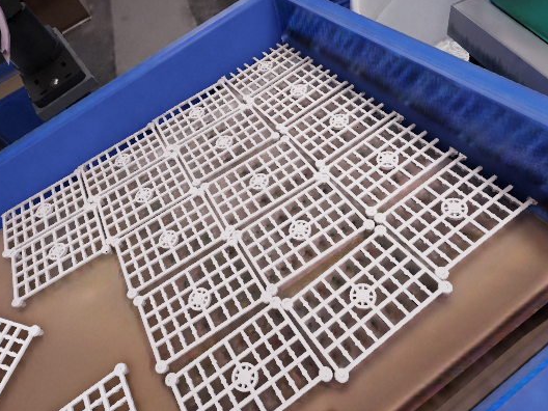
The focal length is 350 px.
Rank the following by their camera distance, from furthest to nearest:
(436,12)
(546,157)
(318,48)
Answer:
1. (436,12)
2. (318,48)
3. (546,157)

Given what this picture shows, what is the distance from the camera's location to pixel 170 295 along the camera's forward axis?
0.28 metres

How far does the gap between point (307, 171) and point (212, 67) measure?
0.18 meters

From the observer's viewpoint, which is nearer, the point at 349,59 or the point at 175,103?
the point at 349,59

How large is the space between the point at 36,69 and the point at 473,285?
0.54m

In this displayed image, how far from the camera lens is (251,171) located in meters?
0.32

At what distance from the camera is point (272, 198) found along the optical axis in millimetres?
302

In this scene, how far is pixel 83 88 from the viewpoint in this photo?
430 millimetres

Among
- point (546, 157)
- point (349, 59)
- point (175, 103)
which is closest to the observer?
point (546, 157)

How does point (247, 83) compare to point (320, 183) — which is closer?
point (320, 183)

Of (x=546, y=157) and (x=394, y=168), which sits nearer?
(x=546, y=157)

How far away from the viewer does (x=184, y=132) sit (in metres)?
0.38

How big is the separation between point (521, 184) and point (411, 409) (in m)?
0.17

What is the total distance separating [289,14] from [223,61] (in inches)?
3.46

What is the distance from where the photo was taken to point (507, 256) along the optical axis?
0.24 m

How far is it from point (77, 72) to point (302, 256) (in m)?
0.36

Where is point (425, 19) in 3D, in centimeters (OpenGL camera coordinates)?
(41.1, 50.7, -97.5)

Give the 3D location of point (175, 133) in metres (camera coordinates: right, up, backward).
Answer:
(-0.107, 0.078, -0.379)

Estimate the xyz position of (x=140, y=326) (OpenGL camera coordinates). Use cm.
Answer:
(-10.6, -9.6, -27.4)

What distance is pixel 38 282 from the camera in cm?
31.1

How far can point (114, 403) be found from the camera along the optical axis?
0.807 ft

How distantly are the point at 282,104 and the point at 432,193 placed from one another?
0.576ft

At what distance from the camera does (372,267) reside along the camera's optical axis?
0.25 m
